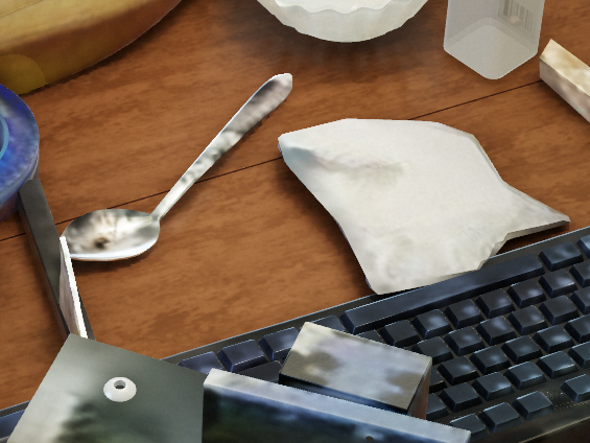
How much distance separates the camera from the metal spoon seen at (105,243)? 163 cm
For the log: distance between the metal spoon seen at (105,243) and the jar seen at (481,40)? 26 cm
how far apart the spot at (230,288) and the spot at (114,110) 16 cm
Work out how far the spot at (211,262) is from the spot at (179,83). 15 cm
